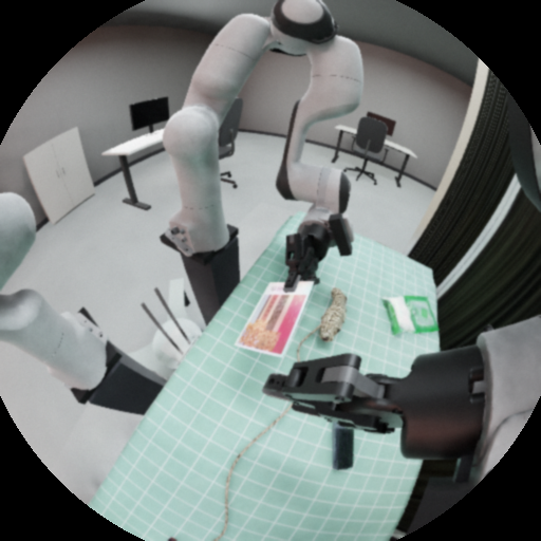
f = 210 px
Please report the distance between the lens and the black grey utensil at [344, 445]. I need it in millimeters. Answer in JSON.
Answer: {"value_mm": 260}
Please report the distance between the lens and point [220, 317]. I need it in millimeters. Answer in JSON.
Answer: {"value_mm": 458}
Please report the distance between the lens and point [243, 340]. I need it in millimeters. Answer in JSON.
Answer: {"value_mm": 299}
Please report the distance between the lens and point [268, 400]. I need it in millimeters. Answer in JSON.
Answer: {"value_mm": 344}
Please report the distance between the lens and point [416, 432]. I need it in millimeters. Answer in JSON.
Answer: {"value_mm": 63}
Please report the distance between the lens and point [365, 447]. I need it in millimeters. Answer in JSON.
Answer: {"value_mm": 273}
